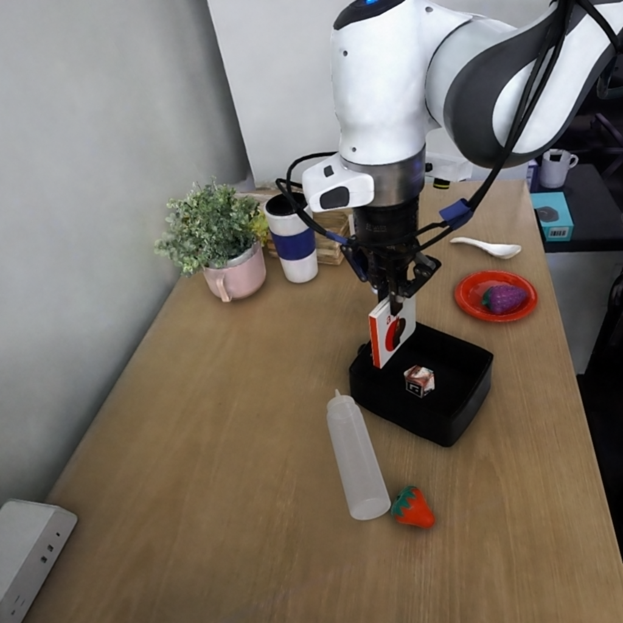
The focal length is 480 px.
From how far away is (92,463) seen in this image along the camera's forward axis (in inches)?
28.34

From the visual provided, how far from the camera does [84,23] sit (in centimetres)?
79.0

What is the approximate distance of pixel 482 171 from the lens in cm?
120.7

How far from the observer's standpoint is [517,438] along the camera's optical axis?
0.642 m

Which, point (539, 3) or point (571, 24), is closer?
point (571, 24)

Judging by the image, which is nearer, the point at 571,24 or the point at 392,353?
the point at 571,24

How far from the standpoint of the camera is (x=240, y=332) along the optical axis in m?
0.881

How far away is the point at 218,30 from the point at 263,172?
0.366m

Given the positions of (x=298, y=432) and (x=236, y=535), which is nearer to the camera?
(x=236, y=535)

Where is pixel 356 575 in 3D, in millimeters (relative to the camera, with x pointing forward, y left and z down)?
(550, -51, 302)

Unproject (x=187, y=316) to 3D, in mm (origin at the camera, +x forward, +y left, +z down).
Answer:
(940, 243, 9)

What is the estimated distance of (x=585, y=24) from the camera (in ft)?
1.132

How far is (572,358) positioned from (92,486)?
1365 millimetres

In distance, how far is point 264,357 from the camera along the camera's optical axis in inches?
32.50

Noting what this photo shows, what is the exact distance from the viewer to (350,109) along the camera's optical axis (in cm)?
44.0

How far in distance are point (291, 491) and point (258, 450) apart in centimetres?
8.2

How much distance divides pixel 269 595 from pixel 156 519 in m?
0.188

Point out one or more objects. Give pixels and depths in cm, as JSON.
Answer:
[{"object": "strawberry toy", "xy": [416, 509], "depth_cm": 55.7}, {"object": "white squeeze bottle", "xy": [368, 499], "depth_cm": 56.1}, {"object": "travel cup", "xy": [291, 245], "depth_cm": 88.8}, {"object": "small reddish-brown cube", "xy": [425, 378], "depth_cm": 68.6}, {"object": "pink mug", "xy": [222, 280], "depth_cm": 90.3}, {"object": "white board book", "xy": [395, 336], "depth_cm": 67.6}]
